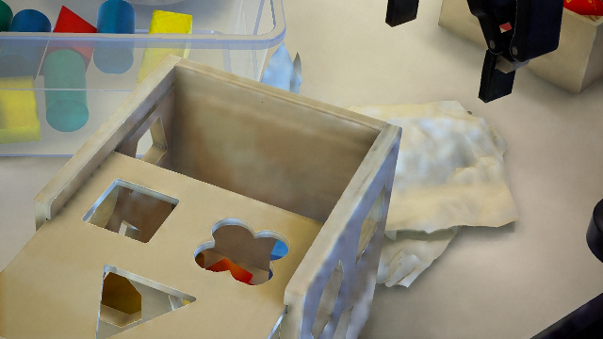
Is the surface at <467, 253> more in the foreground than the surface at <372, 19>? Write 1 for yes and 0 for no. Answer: 1
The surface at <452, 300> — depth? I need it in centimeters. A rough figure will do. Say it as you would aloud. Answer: Seventy-five centimetres.
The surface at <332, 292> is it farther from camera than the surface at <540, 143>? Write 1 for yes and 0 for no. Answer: 0
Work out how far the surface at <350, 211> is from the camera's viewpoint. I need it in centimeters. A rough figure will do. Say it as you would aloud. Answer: Fifty-nine centimetres.
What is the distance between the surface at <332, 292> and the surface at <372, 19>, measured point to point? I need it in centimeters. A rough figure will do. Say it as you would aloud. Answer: Forty-two centimetres.
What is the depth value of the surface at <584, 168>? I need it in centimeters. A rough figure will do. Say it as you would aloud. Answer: Eighty-six centimetres.
